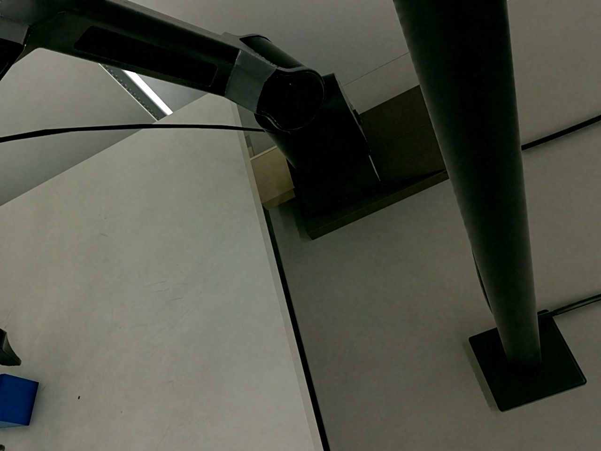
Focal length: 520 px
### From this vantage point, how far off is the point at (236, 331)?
0.560 m.

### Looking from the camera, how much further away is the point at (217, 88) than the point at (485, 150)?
0.276 m.

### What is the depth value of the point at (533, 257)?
0.511 m.

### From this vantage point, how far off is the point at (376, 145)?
0.624 m.

